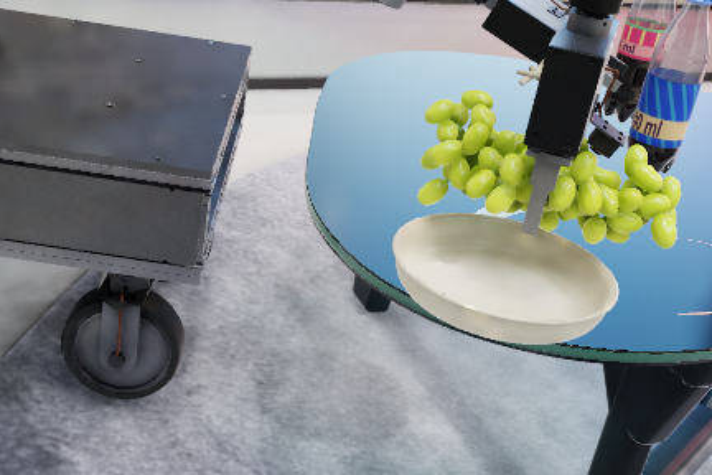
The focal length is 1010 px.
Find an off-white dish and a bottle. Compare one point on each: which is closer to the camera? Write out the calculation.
Off-white dish: pixel (485, 294), depth: about 89.3 cm
Bottle: pixel (655, 112), depth: about 120.2 cm
Depths: 89.3 < 120.2
Answer: off-white dish
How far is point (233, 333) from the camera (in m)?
1.499
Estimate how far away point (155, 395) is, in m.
1.338
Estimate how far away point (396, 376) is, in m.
1.457
